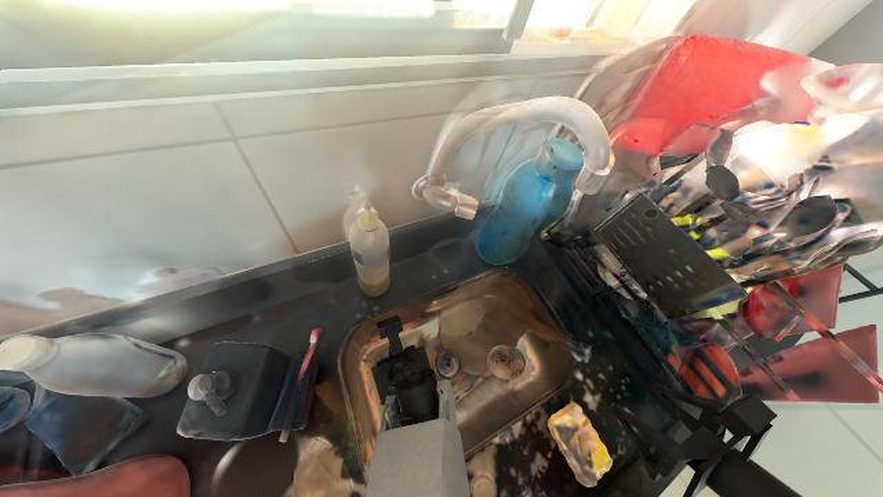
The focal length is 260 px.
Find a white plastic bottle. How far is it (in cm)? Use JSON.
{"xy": [73, 367], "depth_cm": 28.4}
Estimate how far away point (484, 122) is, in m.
0.307
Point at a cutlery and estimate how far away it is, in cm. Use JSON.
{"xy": [824, 169], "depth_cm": 27.2}
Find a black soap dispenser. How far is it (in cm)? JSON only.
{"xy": [269, 367], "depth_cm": 36.0}
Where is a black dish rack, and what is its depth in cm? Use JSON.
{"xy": [632, 238], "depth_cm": 42.9}
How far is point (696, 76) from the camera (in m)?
0.391
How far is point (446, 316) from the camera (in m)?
0.719
